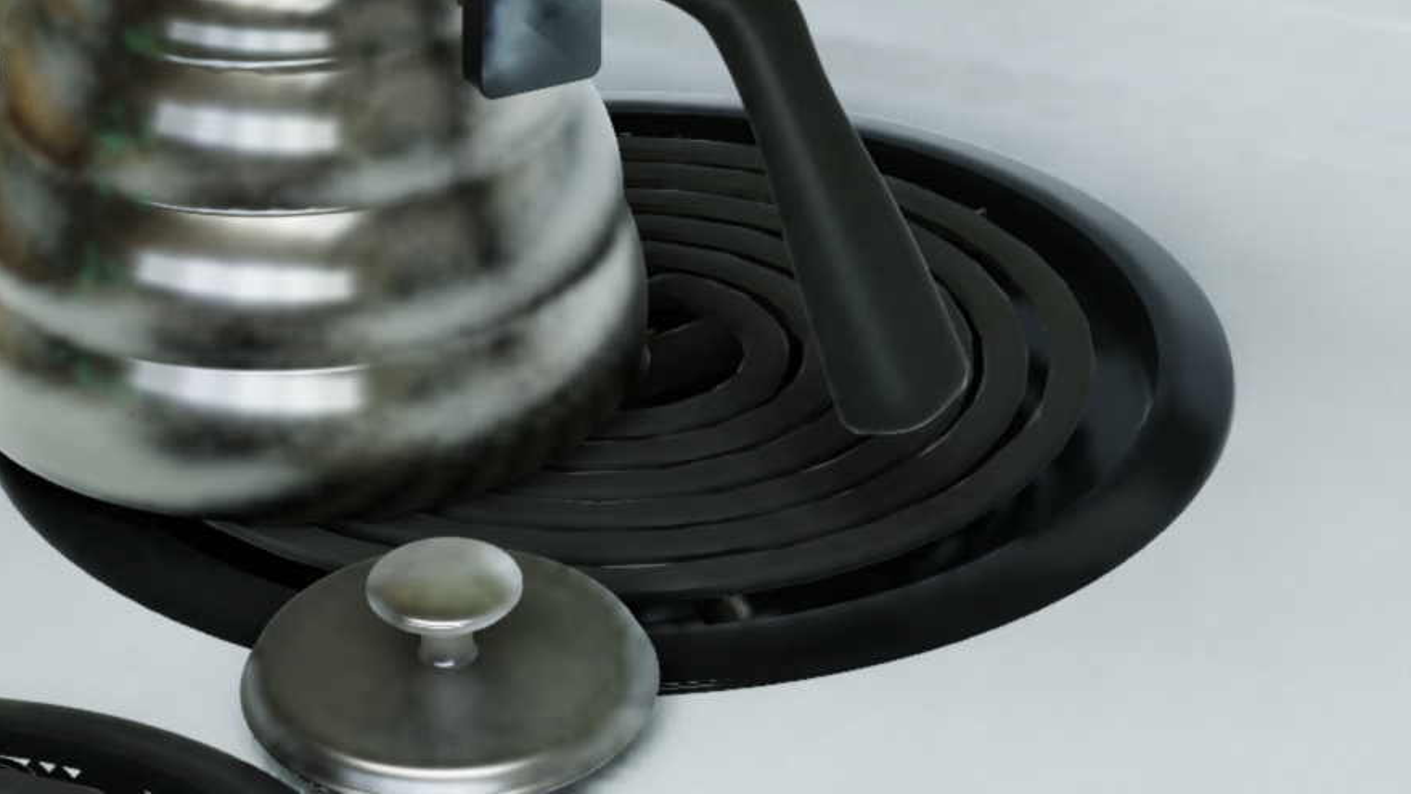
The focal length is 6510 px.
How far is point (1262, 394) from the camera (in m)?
1.279
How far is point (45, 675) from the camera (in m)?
1.188
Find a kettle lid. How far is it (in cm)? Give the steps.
Location: (492, 650)
Edges: (244, 665), (658, 665)
Size in the image = 658 − 244 = 414 px
True size ≈ 7.4 cm
Depth = focal length × true size ÷ size in the image = 6510 × 7.4 ÷ 414 = 116.4 cm
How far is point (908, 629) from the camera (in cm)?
119.3
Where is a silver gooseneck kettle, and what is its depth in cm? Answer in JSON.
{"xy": [184, 196], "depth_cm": 120.1}
